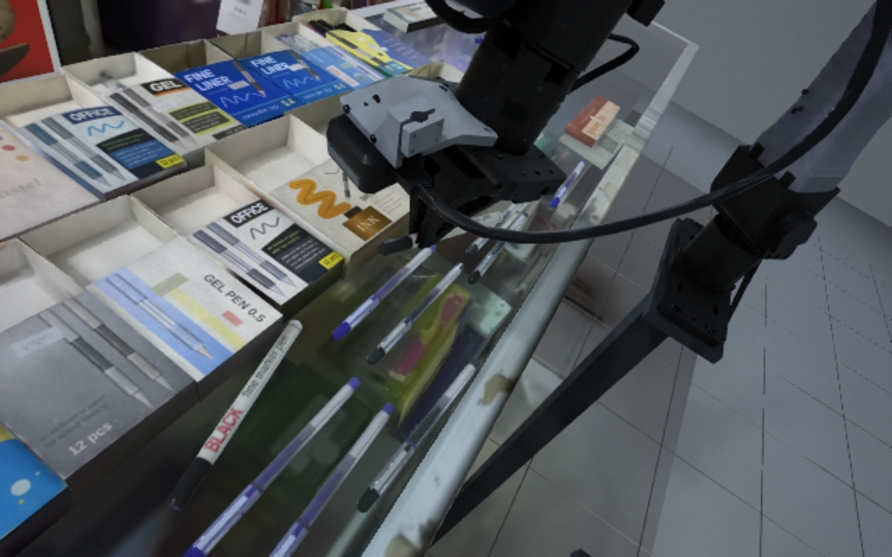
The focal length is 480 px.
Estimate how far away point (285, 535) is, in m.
0.254
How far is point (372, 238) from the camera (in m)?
0.388
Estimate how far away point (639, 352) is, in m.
0.605
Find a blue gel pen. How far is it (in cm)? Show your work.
Pixel: (305, 515)
Edge pixels: (305, 522), (392, 405)
Span in pixels = √((392 - 305)² + (522 - 405)²) = 146 px
Real span ≈ 8.7 cm
Distance = focal length × real span / span in pixels = 480 × 8.7 / 146 = 28.6 cm
